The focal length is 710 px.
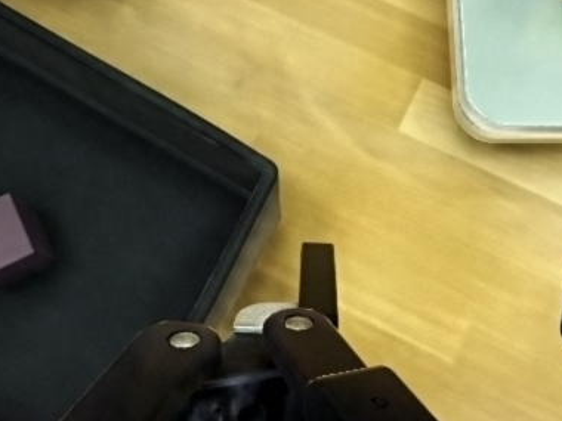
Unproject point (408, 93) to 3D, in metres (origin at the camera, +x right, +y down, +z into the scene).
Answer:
(0.056, -0.051, 0.306)

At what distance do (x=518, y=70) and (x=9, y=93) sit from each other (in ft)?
0.684

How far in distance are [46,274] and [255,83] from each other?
117 millimetres

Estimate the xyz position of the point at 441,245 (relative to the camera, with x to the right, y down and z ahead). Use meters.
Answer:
(0.067, 0.015, 0.291)

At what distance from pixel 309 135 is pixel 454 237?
0.075m

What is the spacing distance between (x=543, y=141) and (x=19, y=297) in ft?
0.722

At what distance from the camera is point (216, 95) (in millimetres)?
309

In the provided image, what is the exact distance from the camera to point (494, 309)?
285 mm

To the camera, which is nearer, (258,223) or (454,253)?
(258,223)

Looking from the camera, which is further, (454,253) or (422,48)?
(422,48)

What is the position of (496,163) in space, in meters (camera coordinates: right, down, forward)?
(0.093, -0.020, 0.298)

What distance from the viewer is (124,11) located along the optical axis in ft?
1.046

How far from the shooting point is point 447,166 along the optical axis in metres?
0.299

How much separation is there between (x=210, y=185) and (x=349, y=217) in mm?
59

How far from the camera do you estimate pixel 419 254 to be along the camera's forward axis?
0.291 meters

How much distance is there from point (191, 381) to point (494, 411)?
20.4cm

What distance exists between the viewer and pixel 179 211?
0.945ft

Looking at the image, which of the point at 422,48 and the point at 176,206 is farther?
the point at 422,48

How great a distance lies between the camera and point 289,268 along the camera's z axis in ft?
0.956

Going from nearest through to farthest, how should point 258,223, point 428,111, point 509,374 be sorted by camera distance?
point 258,223 → point 509,374 → point 428,111

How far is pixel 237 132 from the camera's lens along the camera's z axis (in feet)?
1.000

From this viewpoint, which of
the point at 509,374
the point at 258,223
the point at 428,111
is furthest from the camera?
the point at 428,111

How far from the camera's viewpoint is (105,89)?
25.4cm
